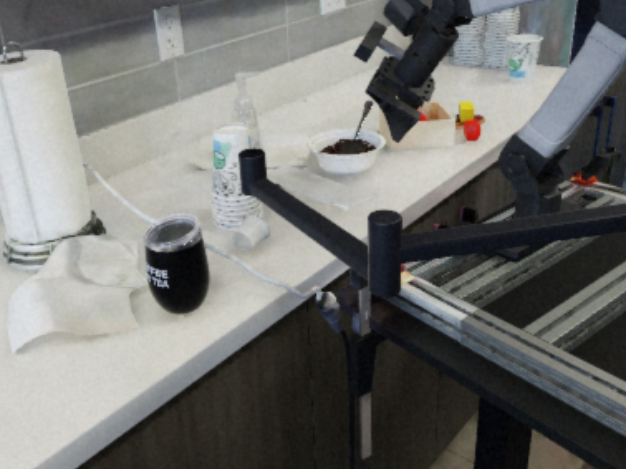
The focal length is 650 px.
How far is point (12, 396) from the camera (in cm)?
78.5
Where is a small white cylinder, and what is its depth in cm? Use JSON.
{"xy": [252, 226], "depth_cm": 105.1}
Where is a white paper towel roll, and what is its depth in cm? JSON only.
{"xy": [22, 136], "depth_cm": 98.1}
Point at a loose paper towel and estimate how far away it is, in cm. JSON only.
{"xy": [98, 292], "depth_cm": 96.0}
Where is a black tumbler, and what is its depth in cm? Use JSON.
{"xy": [174, 294], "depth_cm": 87.6}
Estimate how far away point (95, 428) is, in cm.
73.1
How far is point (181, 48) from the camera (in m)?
1.478
